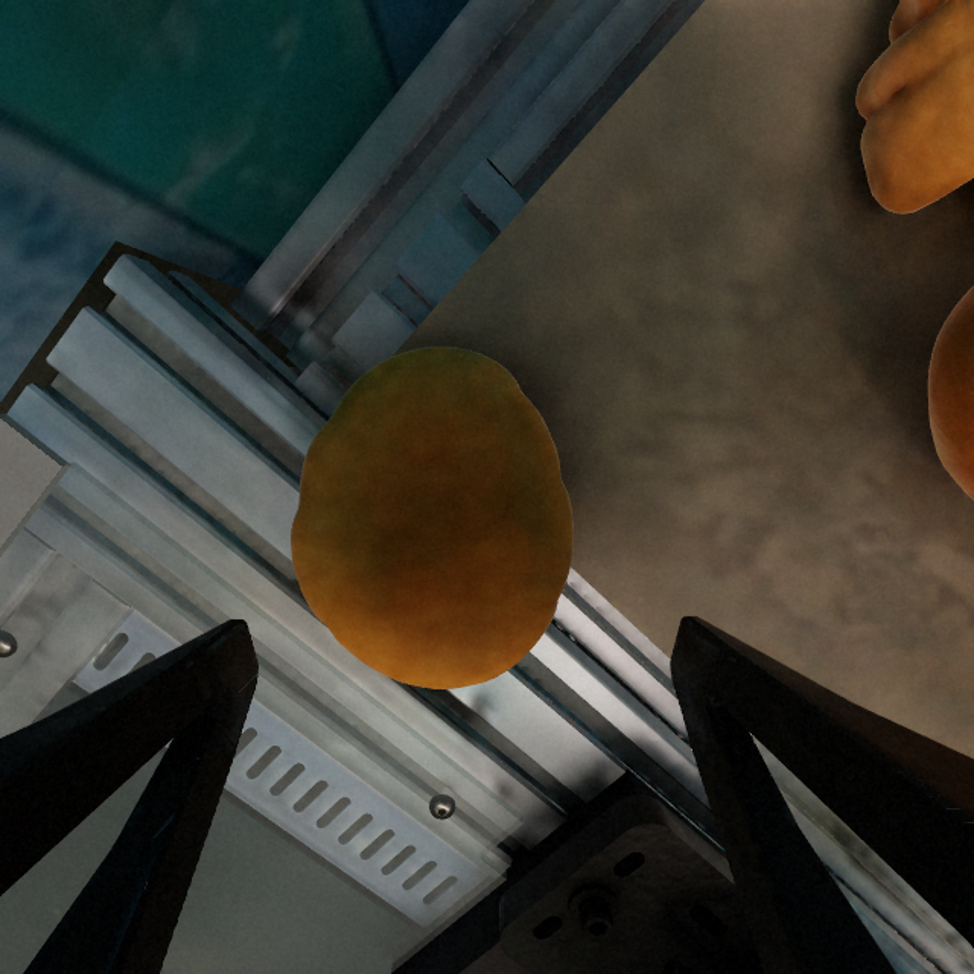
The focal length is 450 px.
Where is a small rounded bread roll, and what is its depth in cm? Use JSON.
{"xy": [378, 536], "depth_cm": 9.9}
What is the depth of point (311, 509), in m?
0.100
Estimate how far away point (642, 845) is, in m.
0.137
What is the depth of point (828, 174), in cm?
12.1
